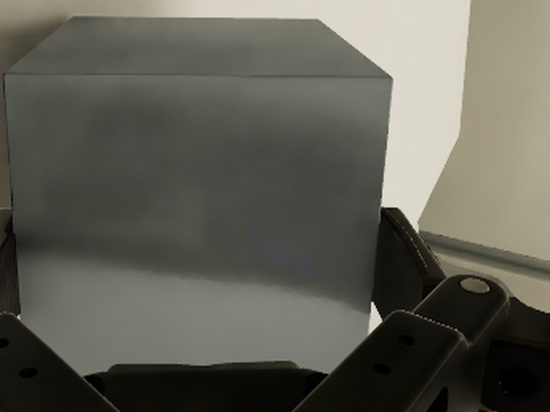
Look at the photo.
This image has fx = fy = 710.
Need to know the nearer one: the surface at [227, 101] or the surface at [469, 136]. The surface at [227, 101]
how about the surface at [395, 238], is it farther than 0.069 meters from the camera Yes
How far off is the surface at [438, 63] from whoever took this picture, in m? 0.780 meters
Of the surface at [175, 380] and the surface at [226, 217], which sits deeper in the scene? The surface at [226, 217]
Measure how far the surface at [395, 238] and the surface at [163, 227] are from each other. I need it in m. 0.050 meters
